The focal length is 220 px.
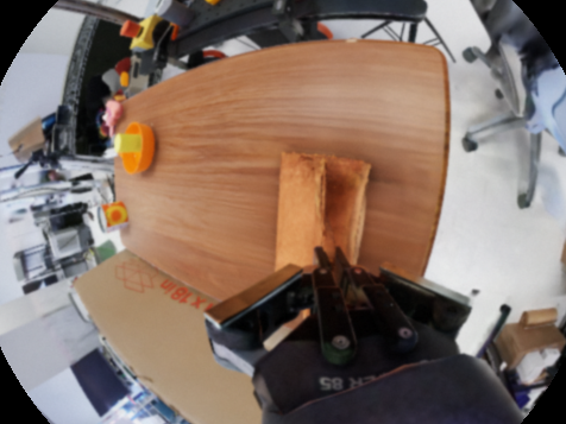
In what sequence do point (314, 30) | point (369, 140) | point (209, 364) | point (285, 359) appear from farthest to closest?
point (314, 30) > point (209, 364) > point (369, 140) > point (285, 359)

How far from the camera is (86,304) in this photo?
276 millimetres

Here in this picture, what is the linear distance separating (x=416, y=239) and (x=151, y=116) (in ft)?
1.367

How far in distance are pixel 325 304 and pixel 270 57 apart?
242 mm

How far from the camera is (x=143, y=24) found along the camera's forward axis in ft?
0.914

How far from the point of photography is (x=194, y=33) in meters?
0.288

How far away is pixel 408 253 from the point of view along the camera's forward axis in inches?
7.02

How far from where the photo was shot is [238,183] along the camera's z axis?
0.244m

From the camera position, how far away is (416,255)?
175 millimetres

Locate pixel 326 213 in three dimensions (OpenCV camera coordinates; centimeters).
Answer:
(3.2, 0.1, 15.9)

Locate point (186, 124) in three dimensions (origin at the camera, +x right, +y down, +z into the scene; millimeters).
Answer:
(-136, -123, 265)

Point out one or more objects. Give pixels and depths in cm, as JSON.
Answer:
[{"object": "pink plush toy", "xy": [113, 108], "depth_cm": 32.2}, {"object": "orange pan", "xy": [143, 163], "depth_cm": 29.0}]

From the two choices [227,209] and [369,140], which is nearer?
[369,140]

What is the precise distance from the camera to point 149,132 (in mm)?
286

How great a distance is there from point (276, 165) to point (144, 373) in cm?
32.4

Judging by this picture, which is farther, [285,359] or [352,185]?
[352,185]

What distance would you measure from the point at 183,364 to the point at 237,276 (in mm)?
151

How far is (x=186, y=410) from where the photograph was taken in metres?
0.158
